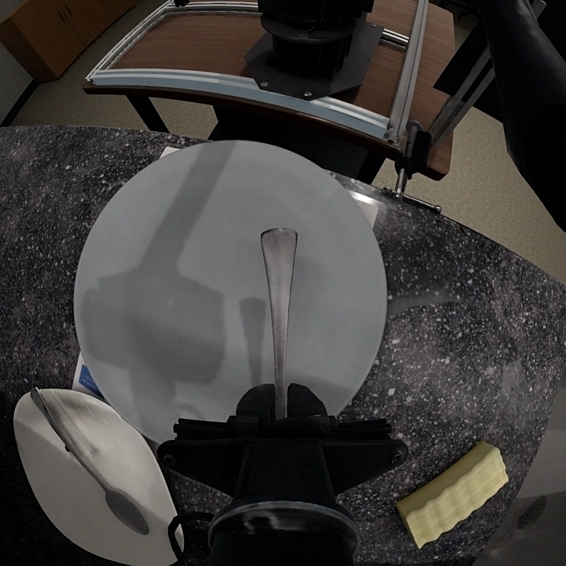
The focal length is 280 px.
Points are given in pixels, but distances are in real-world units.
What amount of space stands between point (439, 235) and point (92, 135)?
0.40m

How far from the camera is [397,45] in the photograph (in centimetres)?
29.0

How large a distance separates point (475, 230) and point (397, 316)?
4.387ft

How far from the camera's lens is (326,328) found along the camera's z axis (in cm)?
20.3

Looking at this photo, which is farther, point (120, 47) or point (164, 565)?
point (120, 47)

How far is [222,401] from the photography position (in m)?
0.20

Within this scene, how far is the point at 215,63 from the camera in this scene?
0.29m

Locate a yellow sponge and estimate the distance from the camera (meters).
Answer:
[480,479], 0.161 meters

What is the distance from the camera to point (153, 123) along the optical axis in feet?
1.52

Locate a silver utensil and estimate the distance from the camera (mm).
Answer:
(114,504), 177 mm

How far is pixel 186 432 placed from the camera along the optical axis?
4.26 inches

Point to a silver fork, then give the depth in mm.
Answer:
(282, 270), 154 mm

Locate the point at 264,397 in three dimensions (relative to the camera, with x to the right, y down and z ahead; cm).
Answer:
(-0.9, 5.6, 12.8)

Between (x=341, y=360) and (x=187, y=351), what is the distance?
11.8cm

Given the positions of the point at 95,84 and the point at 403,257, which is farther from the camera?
the point at 95,84

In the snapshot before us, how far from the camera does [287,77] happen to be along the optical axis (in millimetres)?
259

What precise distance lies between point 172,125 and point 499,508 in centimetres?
180.4

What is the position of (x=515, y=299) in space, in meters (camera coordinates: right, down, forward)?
(0.238, 0.017, 0.213)

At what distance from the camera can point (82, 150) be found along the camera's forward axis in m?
0.25

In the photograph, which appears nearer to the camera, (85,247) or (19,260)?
(85,247)
